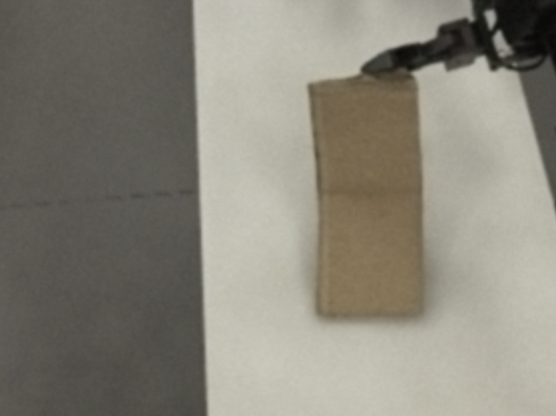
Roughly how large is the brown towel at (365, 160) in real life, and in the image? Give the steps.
Real size ≈ 37.6 cm
Opposite edges: (362, 73), (371, 316)
Apparent size = sqrt((371 - 362)^2 + (316 - 73)^2) = 243 px
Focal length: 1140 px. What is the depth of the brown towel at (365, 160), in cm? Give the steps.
Distance = focal length * real size / apparent size = 1140 * 37.6 / 243 = 176.4 cm
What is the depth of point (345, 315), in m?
1.798
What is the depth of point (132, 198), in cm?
299.5
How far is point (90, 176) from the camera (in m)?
3.048
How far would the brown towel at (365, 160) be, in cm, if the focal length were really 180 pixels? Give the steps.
Distance = focal length * real size / apparent size = 180 * 37.6 / 243 = 27.9 cm
